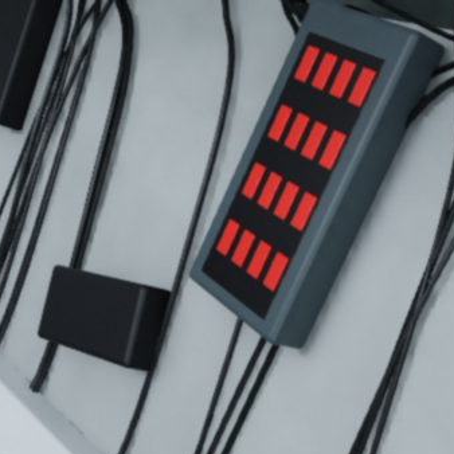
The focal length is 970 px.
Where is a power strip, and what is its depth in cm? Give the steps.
Pixel: (285, 288)
Opposite edges: (239, 317), (382, 19)
Size in pixels = √((382 − 239)² + (317 − 19)²) = 331 px
True size ≈ 19.8 cm
Depth = focal length × true size ÷ size in pixels = 970 × 19.8 ÷ 331 = 58.0 cm
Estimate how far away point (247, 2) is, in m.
0.709
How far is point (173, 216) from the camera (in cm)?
71.8
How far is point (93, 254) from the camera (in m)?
0.788
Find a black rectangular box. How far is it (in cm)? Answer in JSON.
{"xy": [6, 83], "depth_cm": 90.6}
